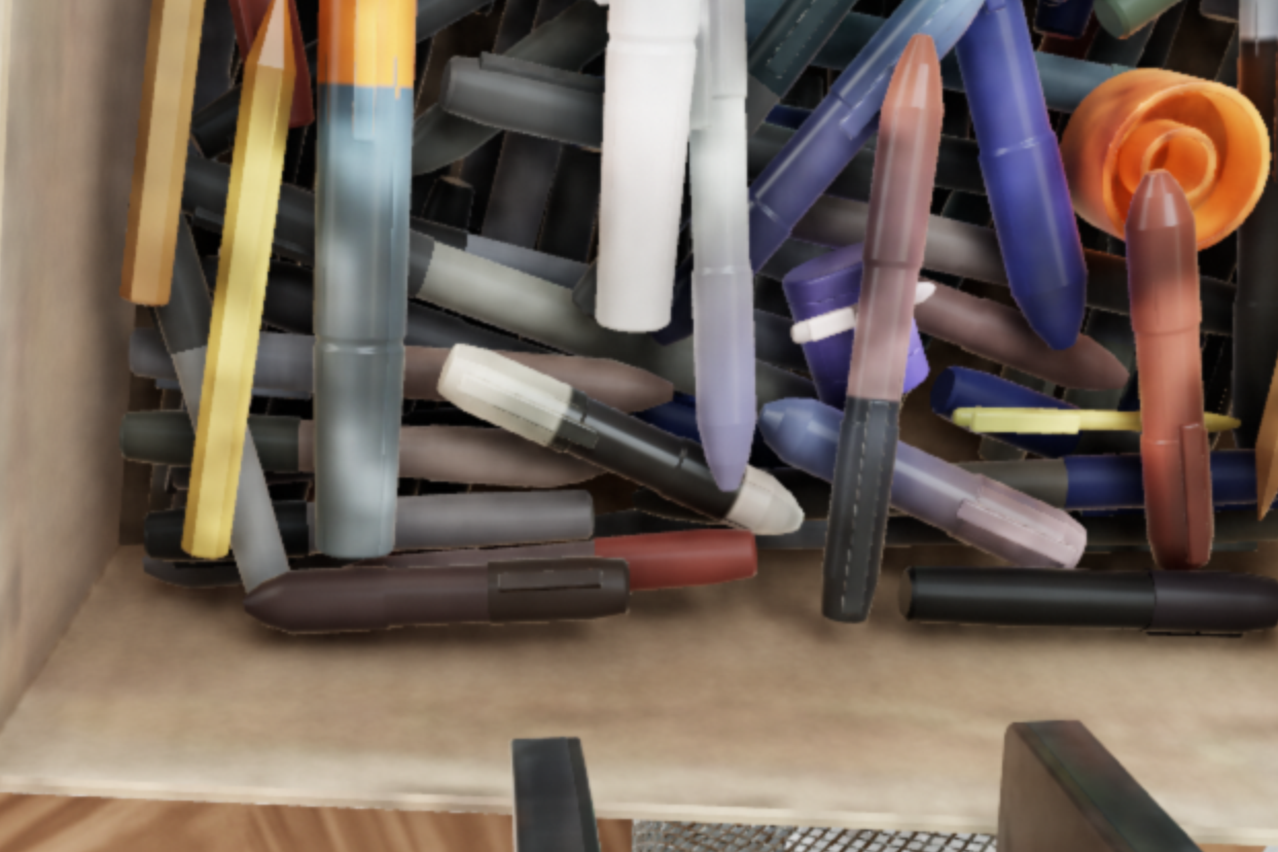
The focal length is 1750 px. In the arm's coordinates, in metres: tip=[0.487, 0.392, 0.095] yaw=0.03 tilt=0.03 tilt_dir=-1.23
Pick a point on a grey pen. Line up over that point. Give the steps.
Grey pen: pixel (713, 264)
Going straight down, the gripper lands at: (615, 428)
Error right in the image ≈ 0.009 m
Error up in the image ≈ 0.038 m
Image right, in the arm's axes = (cos(yaw), sin(yaw)) = (cos(0.03), sin(0.03)) = (1.000, 0.030)
Image up, in the arm's axes = (-sin(yaw), cos(yaw)) = (-0.030, 1.000)
Move = error right × image right + error up × image up = 0.009 × (1.000, 0.030) + 0.038 × (-0.030, 1.000) = (0.008, 0.038) m
New position = tip + move = (0.487, 0.392) + (0.008, 0.038) = (0.495, 0.430) m
Length of the move = √(0.008² + 0.038²) = 0.039 m
Lined up already (within 0.02 m)? 0.039 ≥ 0.02, so no
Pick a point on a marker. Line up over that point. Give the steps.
Marker: pixel (641, 36)
Going straight down, the gripper lands at: (615, 428)
Error right in the image ≈ -0.001 m
Error up in the image ≈ 0.070 m
Image right, in the arm's axes = (cos(yaw), sin(yaw)) = (cos(0.03), sin(0.03)) = (1.000, 0.030)
Image up, in the arm's axes = (-sin(yaw), cos(yaw)) = (-0.030, 1.000)
Move = error right × image right + error up × image up = -0.001 × (1.000, 0.030) + 0.070 × (-0.030, 1.000) = (-0.003, 0.070) m
New position = tip + move = (0.487, 0.392) + (-0.003, 0.070) = (0.484, 0.462) m
Length of the move = √((-0.003)² + 0.070²) = 0.070 m
Lined up already (within 0.02 m)? 0.070 ≥ 0.02, so no
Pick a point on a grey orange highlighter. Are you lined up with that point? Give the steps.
Grey orange highlighter: pixel (361, 66)
Going straight down, the gripper lands at: (615, 428)
Error right in the image ≈ -0.041 m
Error up in the image ≈ 0.067 m
Image right, in the arm's axes = (cos(yaw), sin(yaw)) = (cos(0.03), sin(0.03)) = (1.000, 0.030)
Image up, in the arm's axes = (-sin(yaw), cos(yaw)) = (-0.030, 1.000)
Move = error right × image right + error up × image up = -0.041 × (1.000, 0.030) + 0.067 × (-0.030, 1.000) = (-0.043, 0.066) m
New position = tip + move = (0.487, 0.392) + (-0.043, 0.066) = (0.444, 0.458) m
Length of the move = √((-0.043)² + 0.066²) = 0.079 m
Lined up (within 0.02 m)? 0.079 ≥ 0.02, so no
